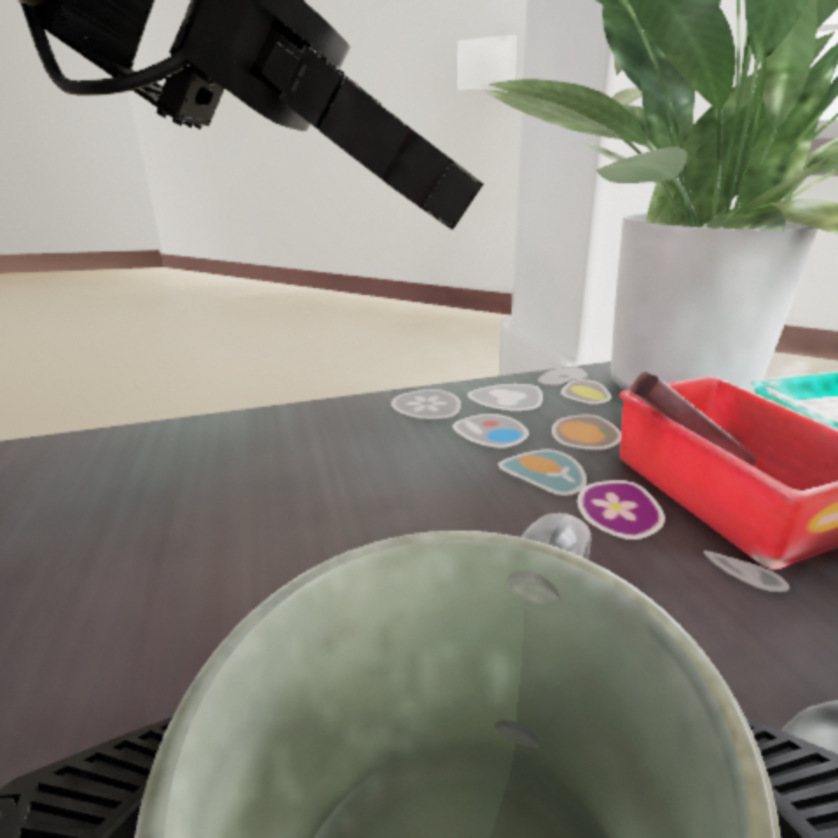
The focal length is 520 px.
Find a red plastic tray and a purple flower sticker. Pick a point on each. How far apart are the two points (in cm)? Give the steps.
Red plastic tray: at (814, 473), depth: about 34.4 cm
Purple flower sticker: at (634, 515), depth: about 33.8 cm
Offset across the image: about 12.3 cm
Depth offset = 34.4 - 33.8 = 0.6 cm
Distance = sqrt(offset across the image^2 + depth offset^2) = sqrt(12.3^2 + 0.6^2) = 12.3 cm
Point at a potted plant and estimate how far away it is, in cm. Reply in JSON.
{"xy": [693, 269], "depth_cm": 42.6}
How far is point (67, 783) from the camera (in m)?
0.087
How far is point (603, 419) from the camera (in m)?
0.465
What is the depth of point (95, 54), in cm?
28.7
